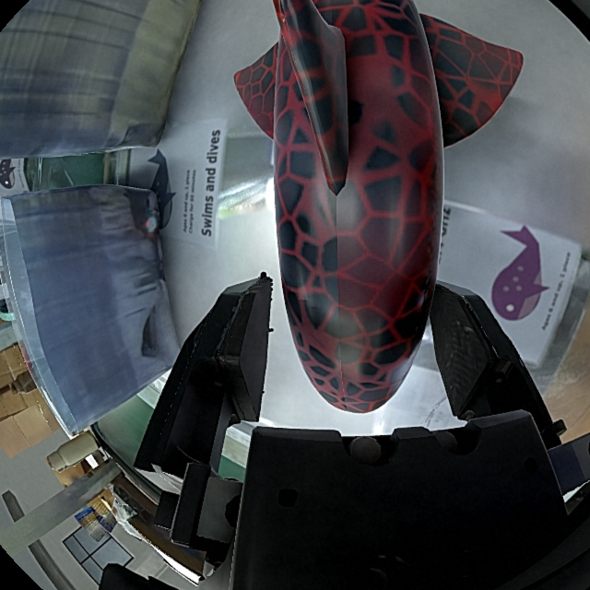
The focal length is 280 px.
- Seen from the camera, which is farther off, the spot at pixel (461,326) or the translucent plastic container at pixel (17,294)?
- The translucent plastic container at pixel (17,294).
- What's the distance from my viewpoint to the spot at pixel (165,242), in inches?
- 9.6 in.
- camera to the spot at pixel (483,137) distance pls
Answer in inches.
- 4.4 in.
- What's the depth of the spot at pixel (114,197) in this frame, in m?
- 0.191 m.
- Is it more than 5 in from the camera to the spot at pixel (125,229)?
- Yes.
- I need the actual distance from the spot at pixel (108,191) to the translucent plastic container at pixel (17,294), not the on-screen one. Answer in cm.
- 11.0 cm.
